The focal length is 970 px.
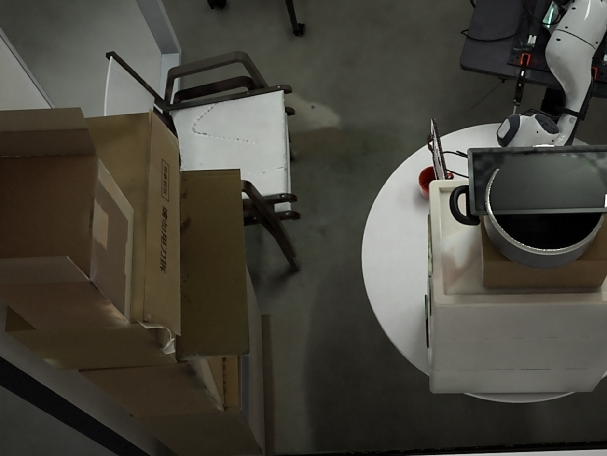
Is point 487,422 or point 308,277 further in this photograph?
point 308,277

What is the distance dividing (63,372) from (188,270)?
47.3 cm

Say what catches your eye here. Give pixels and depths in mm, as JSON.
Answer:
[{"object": "dark flat panel", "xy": [554, 175], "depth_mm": 1896}, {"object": "clamp", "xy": [522, 76], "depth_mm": 2919}, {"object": "chair", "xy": [240, 142], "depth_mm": 3468}, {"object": "white storage cabinet", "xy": [570, 345], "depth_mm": 2359}]

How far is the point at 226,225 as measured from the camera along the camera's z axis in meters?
2.522

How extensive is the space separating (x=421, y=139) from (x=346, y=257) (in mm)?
599

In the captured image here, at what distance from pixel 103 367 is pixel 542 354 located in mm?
1100

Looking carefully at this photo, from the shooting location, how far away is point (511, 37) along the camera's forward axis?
9.924 feet

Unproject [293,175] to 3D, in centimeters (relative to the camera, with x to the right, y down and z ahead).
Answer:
(-4.1, -21.9, 400.7)

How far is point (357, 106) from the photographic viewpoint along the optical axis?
4096mm

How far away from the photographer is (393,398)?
11.828ft

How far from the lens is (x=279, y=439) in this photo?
11.787ft

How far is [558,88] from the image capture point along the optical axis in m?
2.958

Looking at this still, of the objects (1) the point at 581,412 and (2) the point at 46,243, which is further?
(1) the point at 581,412

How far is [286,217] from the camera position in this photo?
11.277 ft

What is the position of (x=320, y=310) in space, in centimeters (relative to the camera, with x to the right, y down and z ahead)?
(6.7, 32.2, 376.7)

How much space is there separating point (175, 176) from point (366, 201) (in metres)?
1.661

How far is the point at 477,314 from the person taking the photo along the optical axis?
2.155m

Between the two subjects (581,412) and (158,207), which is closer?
(158,207)
